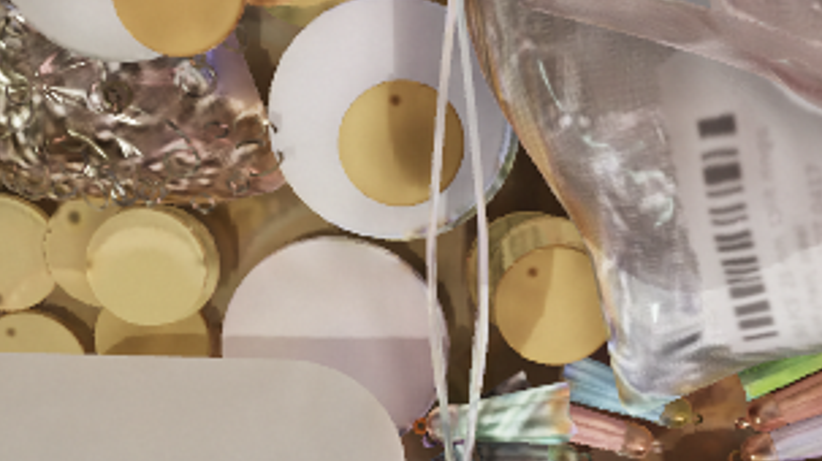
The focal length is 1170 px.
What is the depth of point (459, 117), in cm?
24.6
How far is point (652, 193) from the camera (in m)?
0.223
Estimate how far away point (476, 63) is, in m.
0.243
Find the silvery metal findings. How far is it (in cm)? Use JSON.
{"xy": [164, 128], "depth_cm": 24.1}
